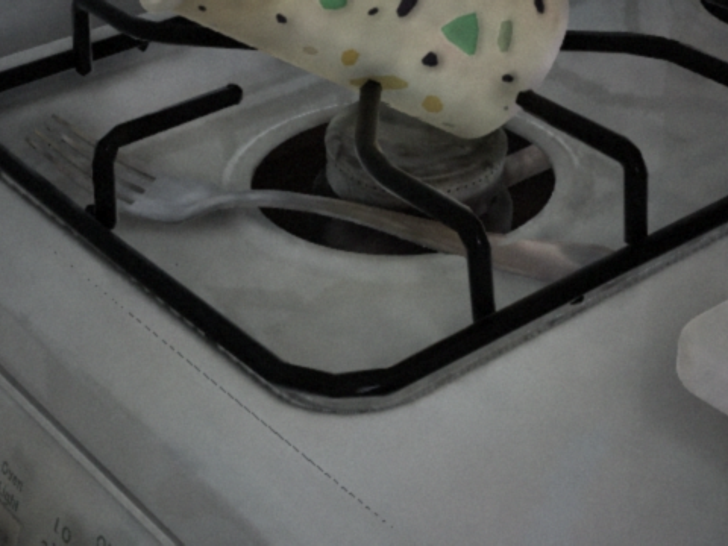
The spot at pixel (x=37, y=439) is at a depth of 38.6 cm.
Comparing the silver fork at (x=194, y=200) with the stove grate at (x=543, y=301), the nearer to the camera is the stove grate.
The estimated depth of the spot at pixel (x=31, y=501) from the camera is 38.8 cm.
